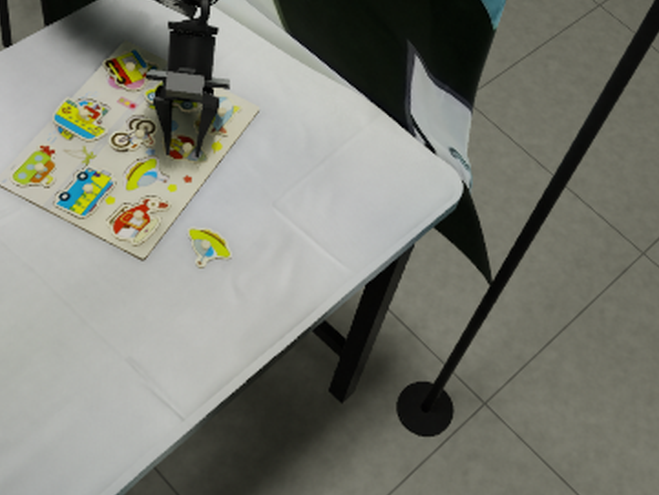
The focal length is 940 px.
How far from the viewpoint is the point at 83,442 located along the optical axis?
105.1 cm

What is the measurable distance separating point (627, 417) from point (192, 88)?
4.330 ft

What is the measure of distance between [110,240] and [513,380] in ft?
3.61

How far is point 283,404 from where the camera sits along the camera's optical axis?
1902 millimetres

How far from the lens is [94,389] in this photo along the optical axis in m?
1.08

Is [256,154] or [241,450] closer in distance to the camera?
[256,154]

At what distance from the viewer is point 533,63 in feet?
8.29

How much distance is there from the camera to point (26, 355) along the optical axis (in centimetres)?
109.7

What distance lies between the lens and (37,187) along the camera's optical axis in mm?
1213

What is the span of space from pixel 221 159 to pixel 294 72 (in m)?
0.20

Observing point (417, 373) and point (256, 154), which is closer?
point (256, 154)

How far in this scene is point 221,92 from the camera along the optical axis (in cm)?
134.1

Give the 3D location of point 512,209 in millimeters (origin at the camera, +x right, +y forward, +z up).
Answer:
(443, 2252, 93)

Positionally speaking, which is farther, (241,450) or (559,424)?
(559,424)

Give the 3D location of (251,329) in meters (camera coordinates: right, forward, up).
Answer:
(-0.096, 1.154, -0.101)

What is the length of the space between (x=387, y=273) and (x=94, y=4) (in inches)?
23.56

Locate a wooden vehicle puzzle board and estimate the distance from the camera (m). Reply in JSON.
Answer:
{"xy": [141, 174], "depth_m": 1.250}

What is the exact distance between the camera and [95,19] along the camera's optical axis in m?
1.39
